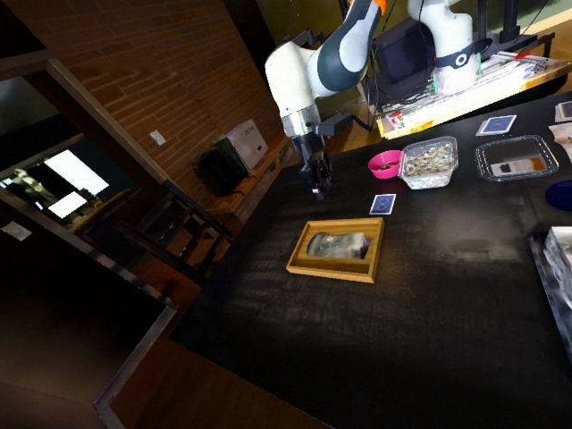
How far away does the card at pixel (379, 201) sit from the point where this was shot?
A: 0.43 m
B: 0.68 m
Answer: B
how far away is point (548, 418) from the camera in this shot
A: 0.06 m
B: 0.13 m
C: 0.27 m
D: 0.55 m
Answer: C
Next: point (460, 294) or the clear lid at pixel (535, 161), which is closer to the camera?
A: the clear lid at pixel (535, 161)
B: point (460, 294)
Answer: B
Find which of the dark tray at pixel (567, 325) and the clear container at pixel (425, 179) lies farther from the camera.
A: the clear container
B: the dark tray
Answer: A
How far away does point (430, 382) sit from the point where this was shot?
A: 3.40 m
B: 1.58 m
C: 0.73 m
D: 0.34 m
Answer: D
